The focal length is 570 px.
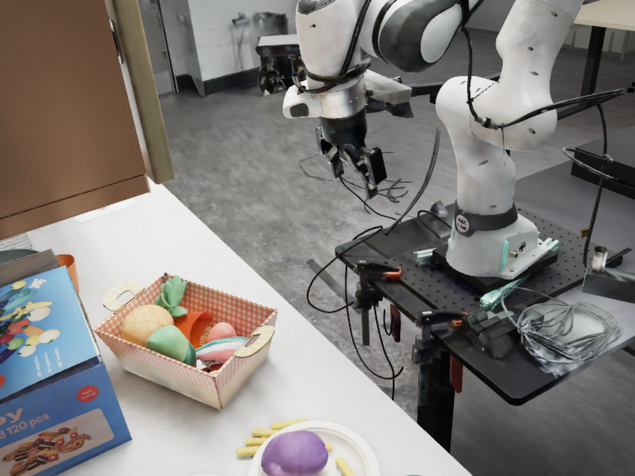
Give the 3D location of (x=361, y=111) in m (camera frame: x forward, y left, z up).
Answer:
(0.895, -0.068, 0.197)

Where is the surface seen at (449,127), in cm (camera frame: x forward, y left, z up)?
(114.5, -26.0, 21.8)

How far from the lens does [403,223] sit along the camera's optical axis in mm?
1543

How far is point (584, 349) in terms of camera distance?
1.10m

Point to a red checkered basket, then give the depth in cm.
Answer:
(224,384), 87.8 cm

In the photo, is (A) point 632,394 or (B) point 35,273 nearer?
(B) point 35,273

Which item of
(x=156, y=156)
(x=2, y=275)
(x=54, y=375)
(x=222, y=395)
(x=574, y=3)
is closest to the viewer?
(x=156, y=156)

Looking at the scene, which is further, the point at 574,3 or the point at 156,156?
the point at 574,3

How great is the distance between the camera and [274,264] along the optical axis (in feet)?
9.42

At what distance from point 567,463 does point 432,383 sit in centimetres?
71.2

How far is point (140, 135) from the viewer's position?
1.497 ft

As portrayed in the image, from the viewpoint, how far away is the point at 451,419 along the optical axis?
145.6cm

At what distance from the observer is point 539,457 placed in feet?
5.96

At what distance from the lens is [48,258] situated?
3.201 ft

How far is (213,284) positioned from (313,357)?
319 mm

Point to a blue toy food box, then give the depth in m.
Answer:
[35,391], 0.748 m

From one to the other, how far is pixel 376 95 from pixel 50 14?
1.974ft

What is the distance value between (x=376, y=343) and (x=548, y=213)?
38.97 inches

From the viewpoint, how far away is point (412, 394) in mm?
2073

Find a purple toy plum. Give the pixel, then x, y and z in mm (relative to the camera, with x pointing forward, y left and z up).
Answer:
[282,450], at (761, 47, -284)
